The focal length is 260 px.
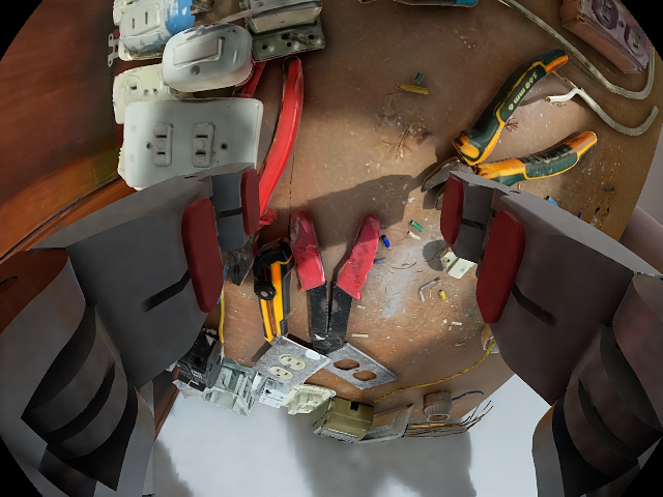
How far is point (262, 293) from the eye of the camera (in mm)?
237

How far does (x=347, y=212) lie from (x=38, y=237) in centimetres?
31.5

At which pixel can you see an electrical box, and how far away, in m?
[226,386], 0.359 m

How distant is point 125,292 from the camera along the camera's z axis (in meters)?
0.041

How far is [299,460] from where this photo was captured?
39.2cm

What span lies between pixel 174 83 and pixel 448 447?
0.719 m

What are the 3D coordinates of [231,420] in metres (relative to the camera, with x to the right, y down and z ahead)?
(-0.208, 0.359, 0.437)

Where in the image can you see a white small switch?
[226,56]

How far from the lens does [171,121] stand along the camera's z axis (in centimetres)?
14.9

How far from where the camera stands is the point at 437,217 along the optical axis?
0.661 feet

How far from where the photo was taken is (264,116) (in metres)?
0.176

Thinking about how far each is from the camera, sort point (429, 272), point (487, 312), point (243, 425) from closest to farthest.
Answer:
point (487, 312)
point (429, 272)
point (243, 425)

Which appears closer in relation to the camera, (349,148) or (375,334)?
(349,148)

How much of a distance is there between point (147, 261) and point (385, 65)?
6.97 inches

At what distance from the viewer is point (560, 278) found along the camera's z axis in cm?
4.0

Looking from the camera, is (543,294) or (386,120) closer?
(543,294)

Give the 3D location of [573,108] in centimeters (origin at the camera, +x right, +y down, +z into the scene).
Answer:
(19.4, -11.3, 12.4)

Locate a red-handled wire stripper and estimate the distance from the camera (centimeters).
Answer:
(309, 278), 24.2 centimeters

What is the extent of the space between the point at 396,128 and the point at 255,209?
114 millimetres

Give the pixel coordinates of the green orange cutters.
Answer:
(477,144)

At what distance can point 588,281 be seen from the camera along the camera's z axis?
0.033 m
